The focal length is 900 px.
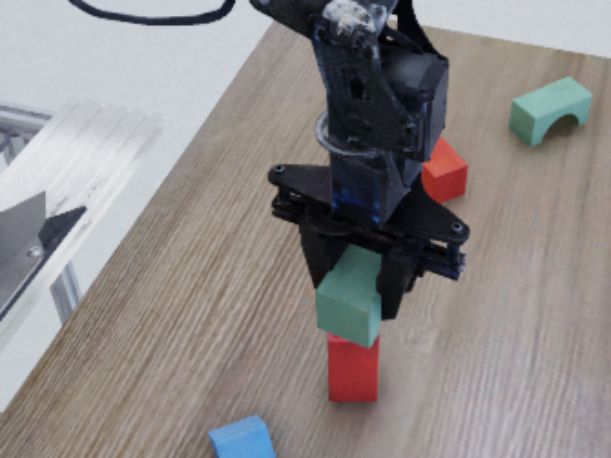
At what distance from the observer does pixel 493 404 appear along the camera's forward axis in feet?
1.759

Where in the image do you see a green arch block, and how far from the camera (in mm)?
(347, 300), 436 mm

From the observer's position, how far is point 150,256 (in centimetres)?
63.3

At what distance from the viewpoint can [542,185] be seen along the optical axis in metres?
0.668

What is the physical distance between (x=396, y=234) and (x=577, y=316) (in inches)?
8.20

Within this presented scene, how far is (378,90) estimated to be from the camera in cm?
34.1

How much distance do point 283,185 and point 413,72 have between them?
0.337 feet

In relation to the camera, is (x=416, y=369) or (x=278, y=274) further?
(x=278, y=274)

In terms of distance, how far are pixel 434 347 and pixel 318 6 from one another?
0.294 metres

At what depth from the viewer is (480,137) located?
71.0 cm

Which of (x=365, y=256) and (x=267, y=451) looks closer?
(x=365, y=256)

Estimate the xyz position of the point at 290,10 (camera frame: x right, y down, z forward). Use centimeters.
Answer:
(-0.5, -8.2, 33.7)

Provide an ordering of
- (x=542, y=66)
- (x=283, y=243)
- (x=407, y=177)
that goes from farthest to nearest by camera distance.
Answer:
(x=542, y=66) > (x=283, y=243) > (x=407, y=177)

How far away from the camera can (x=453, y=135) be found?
713mm

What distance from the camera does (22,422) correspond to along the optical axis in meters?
0.545

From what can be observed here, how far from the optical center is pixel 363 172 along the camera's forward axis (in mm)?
392

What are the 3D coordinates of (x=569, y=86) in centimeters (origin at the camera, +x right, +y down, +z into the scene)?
(21.3, -11.4, 70.4)

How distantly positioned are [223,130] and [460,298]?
0.811ft
